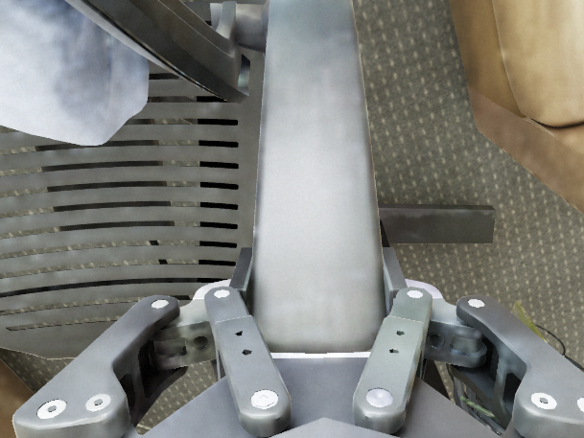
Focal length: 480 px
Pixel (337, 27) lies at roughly 26 centimeters from the camera.
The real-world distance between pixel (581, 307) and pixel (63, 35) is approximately 139 centimeters.
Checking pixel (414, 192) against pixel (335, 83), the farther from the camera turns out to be pixel (414, 192).
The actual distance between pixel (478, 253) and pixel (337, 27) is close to 101 centimeters.
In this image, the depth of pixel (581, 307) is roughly 122 centimeters.
